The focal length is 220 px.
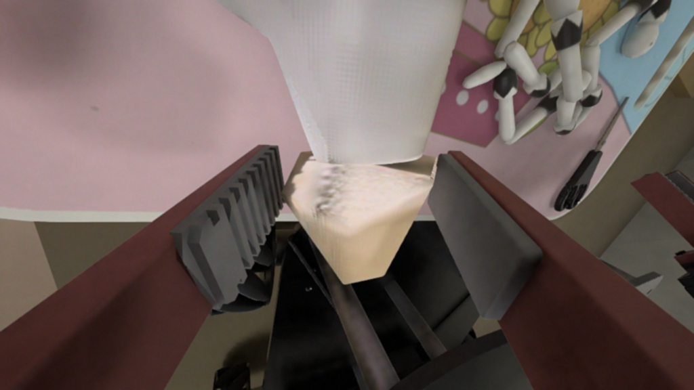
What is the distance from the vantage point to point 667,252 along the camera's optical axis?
114.0 centimetres

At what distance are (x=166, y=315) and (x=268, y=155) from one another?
0.040 m

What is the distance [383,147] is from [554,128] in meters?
0.232

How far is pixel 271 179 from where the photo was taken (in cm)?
6.3

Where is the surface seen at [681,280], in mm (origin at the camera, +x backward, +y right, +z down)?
(-177, 268, 69)

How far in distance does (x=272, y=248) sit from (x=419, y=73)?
9.16 inches

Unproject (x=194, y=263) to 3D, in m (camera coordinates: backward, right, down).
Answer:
(-0.036, -0.025, 0.011)

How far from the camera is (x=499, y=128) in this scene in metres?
0.181

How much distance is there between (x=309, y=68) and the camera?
0.049m

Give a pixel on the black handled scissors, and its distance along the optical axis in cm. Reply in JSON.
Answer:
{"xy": [563, 202], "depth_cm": 27.6}

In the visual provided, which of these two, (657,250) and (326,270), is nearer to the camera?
(326,270)

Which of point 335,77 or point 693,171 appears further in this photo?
point 693,171

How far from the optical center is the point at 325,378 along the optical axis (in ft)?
1.395

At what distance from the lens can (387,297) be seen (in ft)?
1.253

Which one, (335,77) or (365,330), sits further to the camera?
(365,330)

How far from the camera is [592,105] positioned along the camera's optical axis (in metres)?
0.203

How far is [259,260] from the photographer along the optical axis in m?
0.232

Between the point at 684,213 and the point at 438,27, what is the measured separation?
0.320 metres
